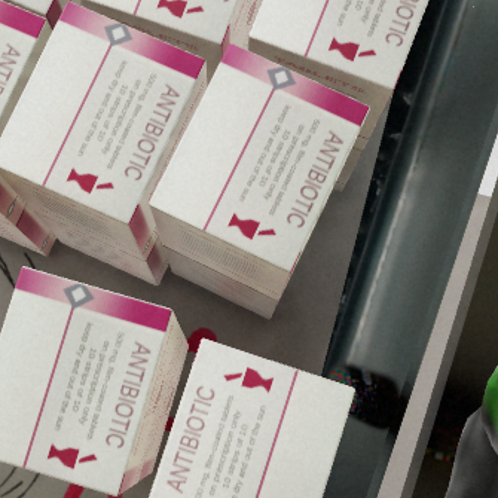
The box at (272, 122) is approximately 2 inches in width.
